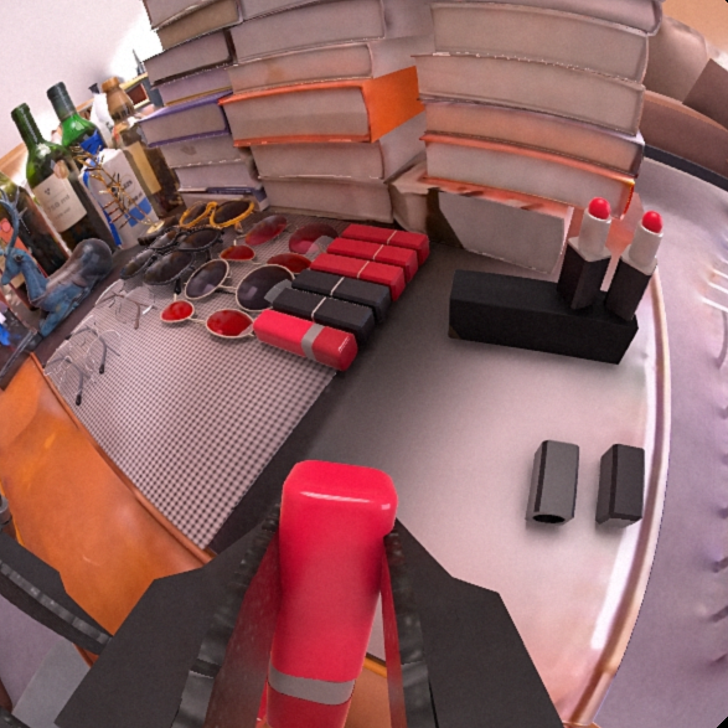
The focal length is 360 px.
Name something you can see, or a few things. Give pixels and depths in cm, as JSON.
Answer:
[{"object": "clear glasses", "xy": [82, 375], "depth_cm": 26.8}, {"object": "red lipstick", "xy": [316, 344], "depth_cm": 22.2}, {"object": "book", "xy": [485, 32], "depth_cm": 16.6}]

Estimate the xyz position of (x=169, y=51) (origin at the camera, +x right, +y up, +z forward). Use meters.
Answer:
(-0.218, 0.355, 0.248)

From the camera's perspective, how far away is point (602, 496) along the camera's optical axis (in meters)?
0.145

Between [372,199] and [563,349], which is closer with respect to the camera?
[563,349]

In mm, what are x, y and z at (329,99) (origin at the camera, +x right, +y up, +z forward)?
(-26, 208, 226)

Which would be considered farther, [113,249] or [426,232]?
[113,249]

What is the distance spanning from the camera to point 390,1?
159mm

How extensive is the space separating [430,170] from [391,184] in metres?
0.036

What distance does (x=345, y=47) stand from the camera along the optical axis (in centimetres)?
19.3

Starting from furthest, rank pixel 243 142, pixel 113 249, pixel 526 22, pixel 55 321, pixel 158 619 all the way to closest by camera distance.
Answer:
pixel 113 249
pixel 55 321
pixel 243 142
pixel 526 22
pixel 158 619

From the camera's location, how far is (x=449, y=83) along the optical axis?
0.211 metres

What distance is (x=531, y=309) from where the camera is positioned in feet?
0.625

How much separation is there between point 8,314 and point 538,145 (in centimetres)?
61.2

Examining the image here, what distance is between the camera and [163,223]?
1.400 feet

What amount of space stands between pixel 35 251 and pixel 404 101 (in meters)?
0.506

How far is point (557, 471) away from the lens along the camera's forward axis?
0.485ft

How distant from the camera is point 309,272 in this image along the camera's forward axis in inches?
10.60

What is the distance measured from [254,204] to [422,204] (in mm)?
216
